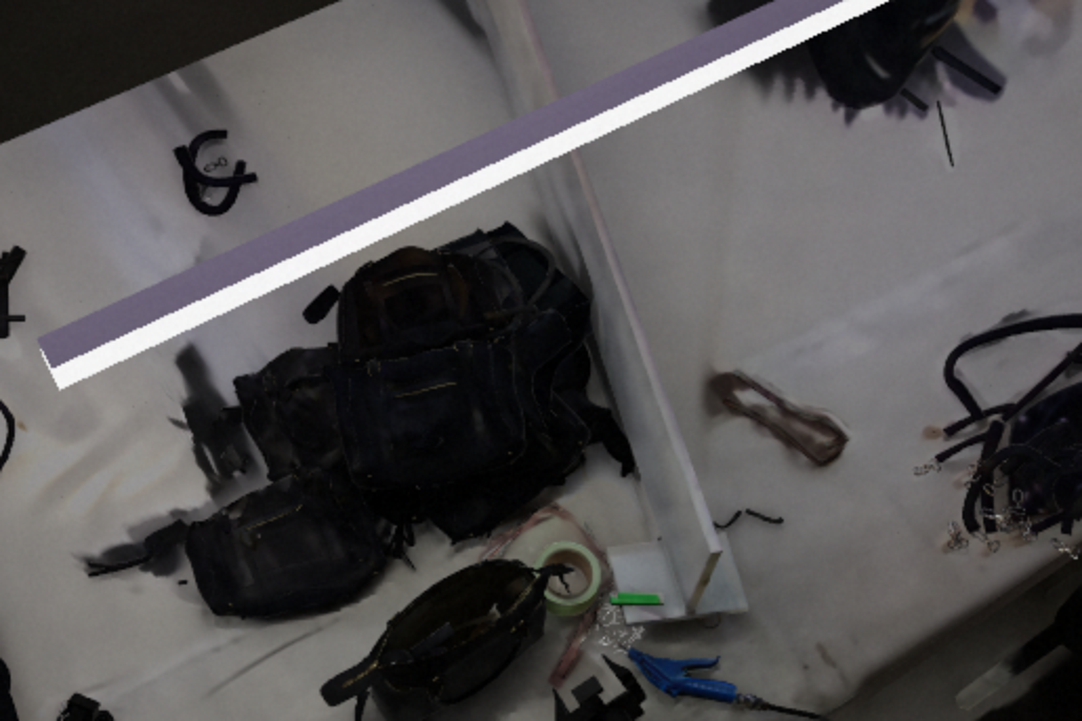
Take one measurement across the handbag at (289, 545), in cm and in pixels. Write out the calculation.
Actual span ≈ 31.3 cm
Edges: (197, 586), (368, 511)
Apparent span = √((368 - 197)² + (586 - 511)²) = 187 px
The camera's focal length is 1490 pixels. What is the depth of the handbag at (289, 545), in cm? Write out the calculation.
Depth = focal length · actual span / apparent span = 1490 · 31.3 / 187 = 249.4 cm
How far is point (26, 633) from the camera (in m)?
2.498
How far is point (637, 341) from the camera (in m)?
2.419
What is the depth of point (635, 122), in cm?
308.2
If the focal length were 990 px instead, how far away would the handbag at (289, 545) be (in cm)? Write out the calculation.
Depth = focal length · actual span / apparent span = 990 · 31.3 / 187 = 165.7 cm
